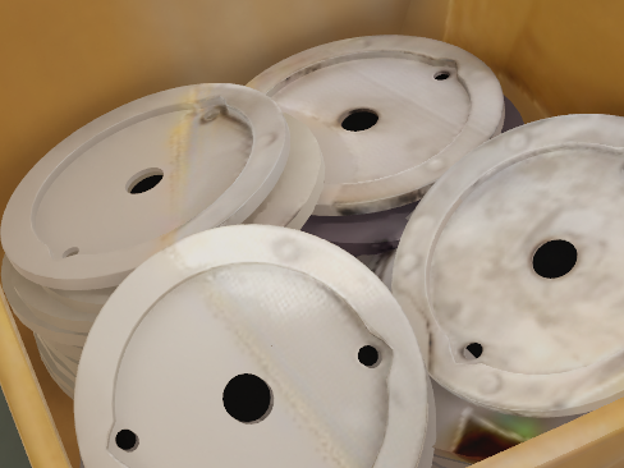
In this photo, does the round plate at (365,444) lie less than 61 cm from the point the shot was taken from?

yes

How far back from the lens is the spot at (326,93)? Report lengths in cm.

roughly 42.4 cm

50 cm: is the spot at (436,174) farther than that from the camera?

no

I'd like to know the distance between the spot at (524,85) and the round plate at (365,444). Report lengths in cm.

roughly 13.9 cm

Is the spot at (152,136) nearer than 100 cm to the camera or not?

yes

Camera-to-spot at (524,85) range? Report lengths in cm.

roughly 41.0 cm

Looking at this photo, what's the depth of the spot at (79,384)? Report lengths in cm.

roughly 33.3 cm

Estimate the true distance between the spot at (441,54) and the spot at (326,93). Report lengths in cm.

roughly 4.0 cm

